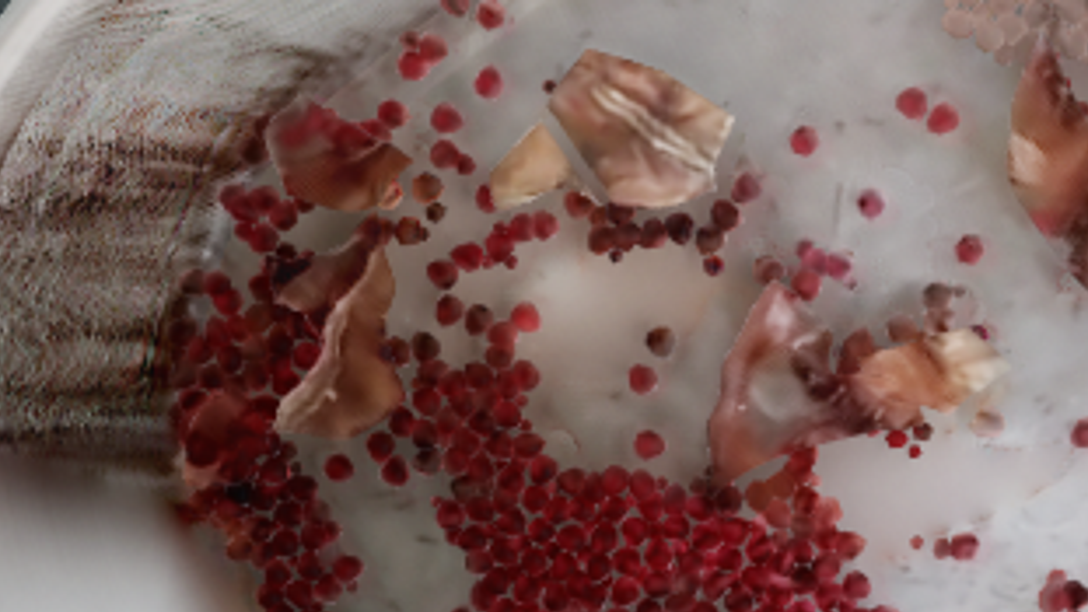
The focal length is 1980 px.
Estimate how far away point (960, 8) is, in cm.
29.4
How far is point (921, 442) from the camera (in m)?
0.304
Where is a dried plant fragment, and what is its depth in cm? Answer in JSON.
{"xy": [802, 410], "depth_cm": 29.8}
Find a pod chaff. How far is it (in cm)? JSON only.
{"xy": [362, 271], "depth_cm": 30.1}
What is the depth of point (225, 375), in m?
0.308
